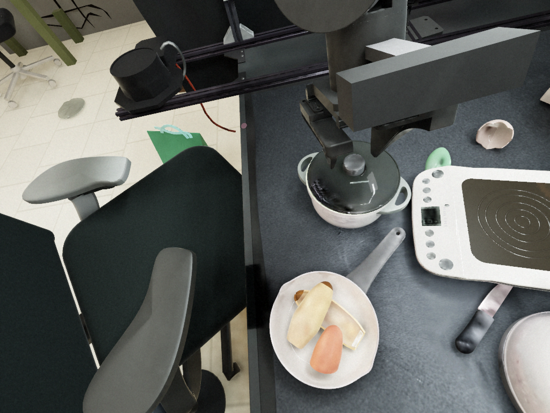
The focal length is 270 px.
From where this photo was taken, how far away is the white pot near (330, 215)?
=> 34.5 centimetres.
I'm checking: the knife near (497, 294) further than 19 centimetres from the camera?
=> Yes.
Estimate depth: point (61, 310).
=> 56.0 centimetres.
Length of the straight line joining point (314, 254) and the knife near (497, 294)?
=> 20.7 centimetres.
